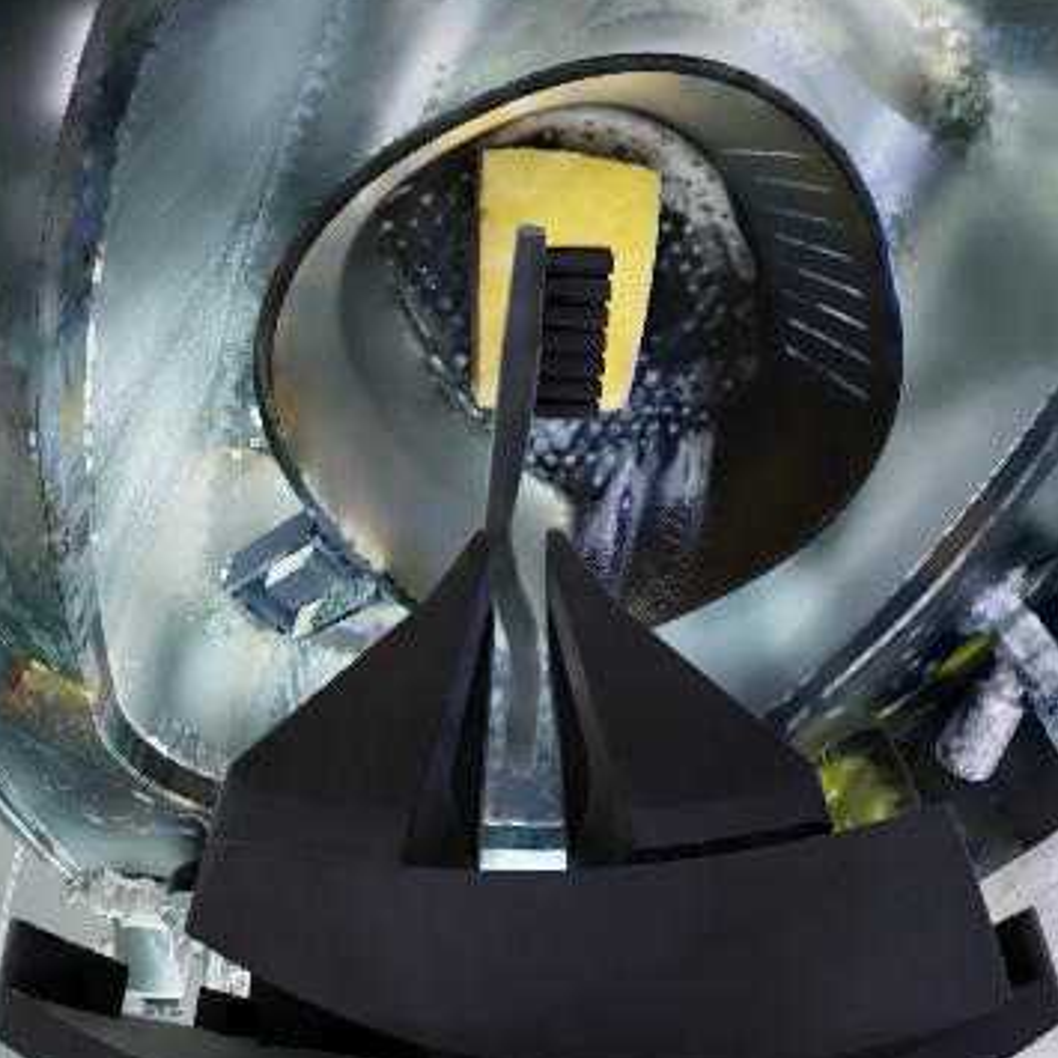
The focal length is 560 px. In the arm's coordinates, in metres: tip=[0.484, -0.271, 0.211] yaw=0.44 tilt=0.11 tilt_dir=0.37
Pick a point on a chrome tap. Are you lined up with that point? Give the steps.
Chrome tap: at (990, 615)
Spot straight below the gripper: (482, 326)
Gap right in the image ≈ 0.223 m
Gap up in the image ≈ -0.083 m
Image right, in the arm's axes = (cos(yaw), sin(yaw)) = (cos(0.44), sin(0.44)) = (0.905, 0.426)
Image up, in the arm's axes = (-sin(yaw), cos(yaw)) = (-0.426, 0.905)
Move = gap right * image right + gap up * image up = 0.223 * (0.905, 0.426) + (-0.083) * (-0.426, 0.905) = (0.237, 0.020) m
Goal = tip + move = (0.484, -0.271) + (0.237, 0.020) = (0.721, -0.251) m
Distance to move = sqrt(0.237^2 + 0.020^2) = 0.238 m
Lined up (within 0.02 m)? 0.238 >= 0.02, so no
